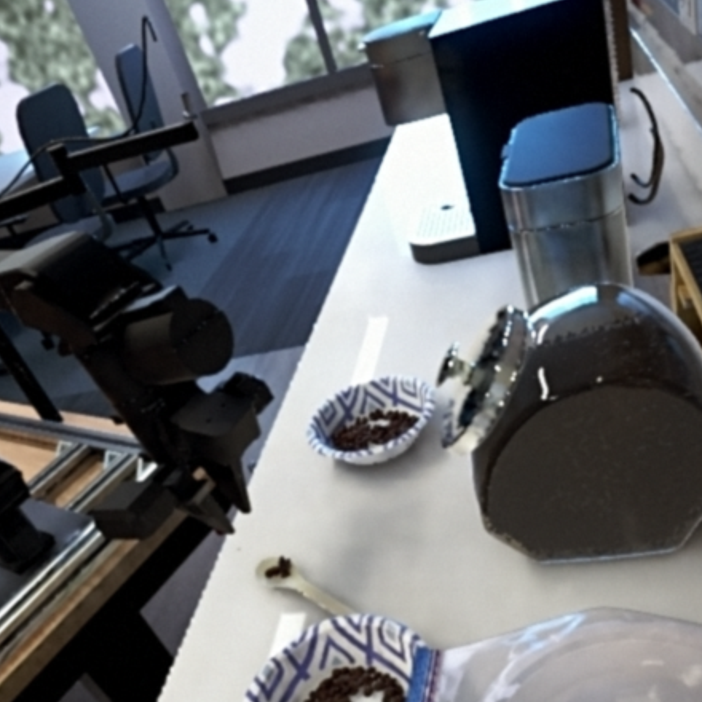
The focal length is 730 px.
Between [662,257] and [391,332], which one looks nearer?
[662,257]

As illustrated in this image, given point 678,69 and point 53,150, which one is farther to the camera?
point 678,69

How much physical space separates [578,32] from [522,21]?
2.92 inches

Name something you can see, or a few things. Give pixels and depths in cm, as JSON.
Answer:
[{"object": "bowl", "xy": [374, 638], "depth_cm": 56.5}, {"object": "metal bin", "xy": [548, 208], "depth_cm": 76.4}]

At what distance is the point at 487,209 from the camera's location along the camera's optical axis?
1.130 metres

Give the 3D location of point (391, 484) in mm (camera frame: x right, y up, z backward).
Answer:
(43, -141, -763)

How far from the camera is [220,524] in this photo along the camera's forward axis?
25.15 inches

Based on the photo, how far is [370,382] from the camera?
0.882m

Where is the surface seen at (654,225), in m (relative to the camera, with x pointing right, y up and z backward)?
(0.447, 0.183, -1.077)

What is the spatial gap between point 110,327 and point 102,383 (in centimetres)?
6.0

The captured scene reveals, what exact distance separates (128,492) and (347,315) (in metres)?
0.610

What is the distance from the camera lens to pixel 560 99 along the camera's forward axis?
1.027 metres

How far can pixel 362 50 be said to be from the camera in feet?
3.769

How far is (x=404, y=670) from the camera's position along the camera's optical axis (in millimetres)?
546

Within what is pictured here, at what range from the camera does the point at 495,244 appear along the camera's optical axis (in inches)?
45.55

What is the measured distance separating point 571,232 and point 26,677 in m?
0.804

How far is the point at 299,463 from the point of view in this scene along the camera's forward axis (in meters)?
0.847
